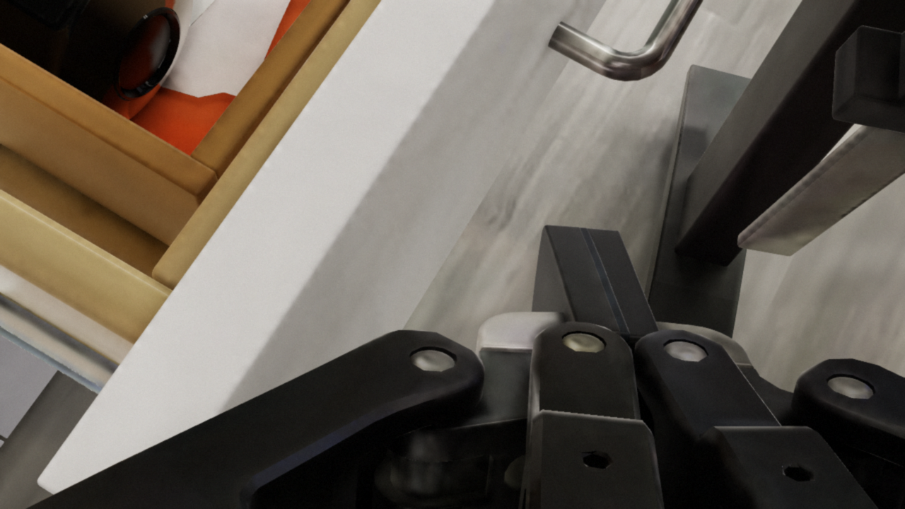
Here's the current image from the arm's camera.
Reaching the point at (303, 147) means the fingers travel 0.046 meters to the left, 0.013 meters up and 0.031 meters forward.
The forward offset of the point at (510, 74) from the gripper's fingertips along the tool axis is 0.115 meters.
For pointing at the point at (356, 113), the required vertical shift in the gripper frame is up.
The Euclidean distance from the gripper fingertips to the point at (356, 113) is 0.055 meters.
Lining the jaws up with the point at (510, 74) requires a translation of 0.002 meters to the left and 0.004 meters up.
